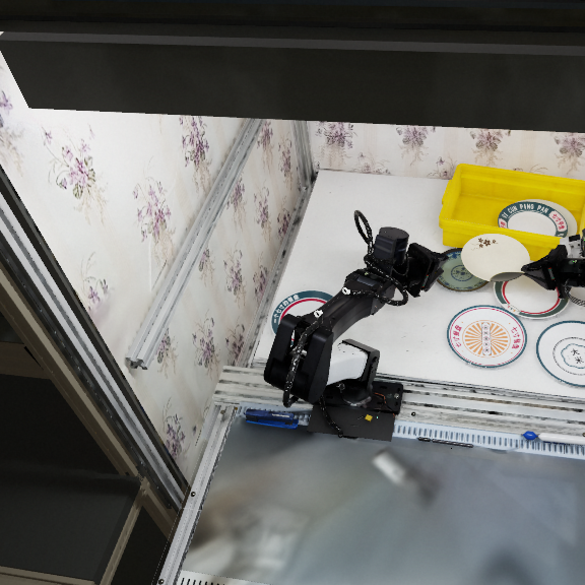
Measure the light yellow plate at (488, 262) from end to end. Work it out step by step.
Actual size ≈ 15.5 cm
Edge pixels: (461, 257), (529, 257)
Apparent size = 529 − 461 = 68 px
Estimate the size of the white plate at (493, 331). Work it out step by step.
Actual size ≈ 18.3 cm
Edge pixels: (446, 336), (527, 336)
Apparent size = 527 − 446 = 81 px
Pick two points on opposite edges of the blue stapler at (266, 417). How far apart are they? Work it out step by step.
Actual size ≈ 11.4 cm
Edge pixels: (244, 414), (298, 422)
Apparent size = √((298 − 244)² + (422 − 414)²) = 55 px
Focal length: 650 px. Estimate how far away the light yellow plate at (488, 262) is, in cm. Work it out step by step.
Distance from the camera = focal length × actual size / apparent size = 650 × 15.5 / 68 = 148.2 cm
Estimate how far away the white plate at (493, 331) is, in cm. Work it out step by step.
Distance from the camera = focal length × actual size / apparent size = 650 × 18.3 / 81 = 146.9 cm
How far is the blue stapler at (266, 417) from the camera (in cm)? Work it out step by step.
Distance from the camera = focal length × actual size / apparent size = 650 × 11.4 / 55 = 134.7 cm
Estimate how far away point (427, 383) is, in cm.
148.7
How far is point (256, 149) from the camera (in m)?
1.602
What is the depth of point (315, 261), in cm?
172.4
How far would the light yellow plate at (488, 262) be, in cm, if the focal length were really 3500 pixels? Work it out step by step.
Distance from the camera = focal length × actual size / apparent size = 3500 × 15.5 / 68 = 797.8 cm
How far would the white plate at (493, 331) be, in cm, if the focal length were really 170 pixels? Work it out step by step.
Distance from the camera = focal length × actual size / apparent size = 170 × 18.3 / 81 = 38.4 cm
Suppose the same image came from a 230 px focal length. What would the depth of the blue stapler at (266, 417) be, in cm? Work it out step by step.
Distance from the camera = focal length × actual size / apparent size = 230 × 11.4 / 55 = 47.7 cm
